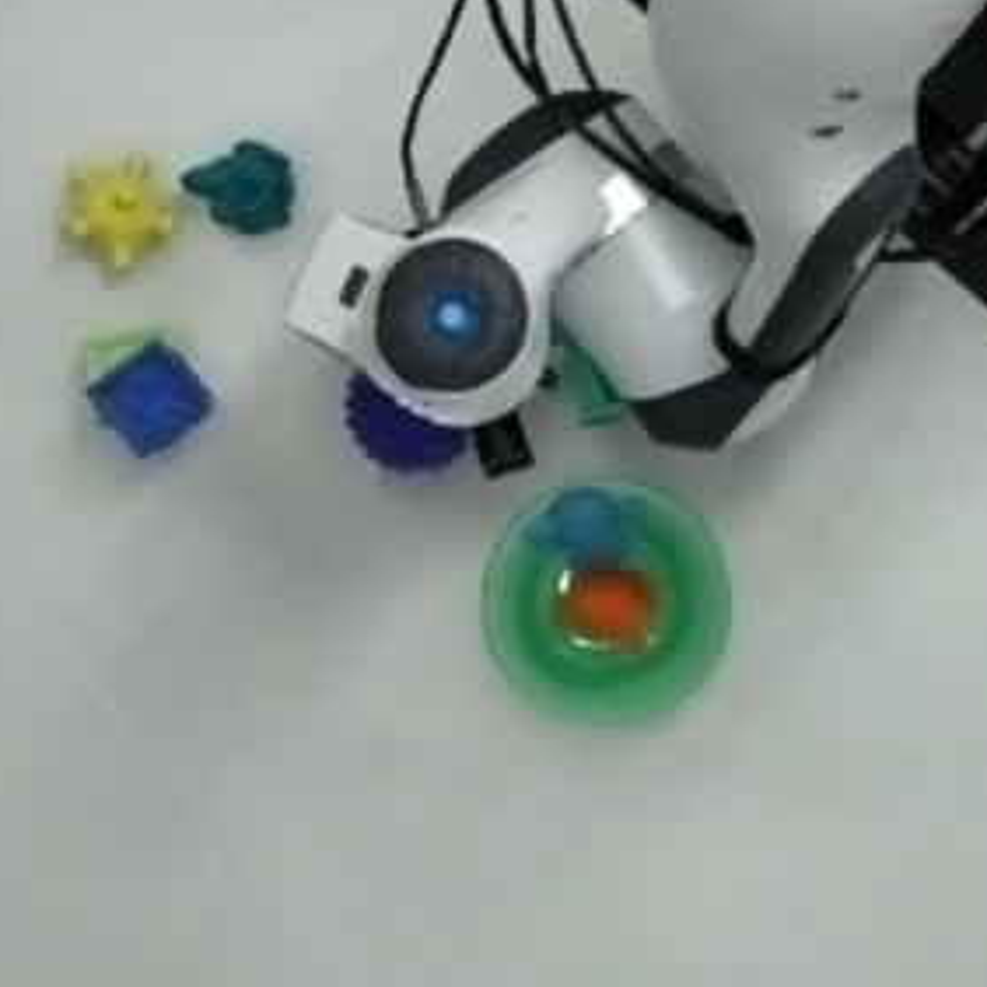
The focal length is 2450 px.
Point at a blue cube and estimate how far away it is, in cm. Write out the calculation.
Location: (155, 414)
Opposite edges: (123, 360), (180, 437)
Size in the image = √((180 - 123)² + (437 - 360)²) = 96 px
Actual size ≈ 5.6 cm
Depth = focal length · actual size / size in the image = 2450 · 5.6 / 96 = 142.9 cm
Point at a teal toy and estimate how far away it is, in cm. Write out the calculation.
Location: (253, 166)
Opposite edges: (215, 220), (281, 154)
Size in the image = √((281 - 215)² + (220 - 154)²) = 93 px
Actual size ≈ 5.9 cm
Depth = focal length · actual size / size in the image = 2450 · 5.9 / 93 = 155.4 cm
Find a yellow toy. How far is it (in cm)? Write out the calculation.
Location: (103, 204)
Opposite edges: (90, 165), (136, 262)
Size in the image = √((136 - 90)² + (262 - 165)²) = 107 px
Actual size ≈ 7.1 cm
Depth = focal length · actual size / size in the image = 2450 · 7.1 / 107 = 162.6 cm
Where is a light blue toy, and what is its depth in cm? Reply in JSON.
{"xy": [596, 523], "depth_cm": 147.7}
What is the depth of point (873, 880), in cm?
158.3
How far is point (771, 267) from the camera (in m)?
1.017
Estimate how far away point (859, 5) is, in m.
0.850
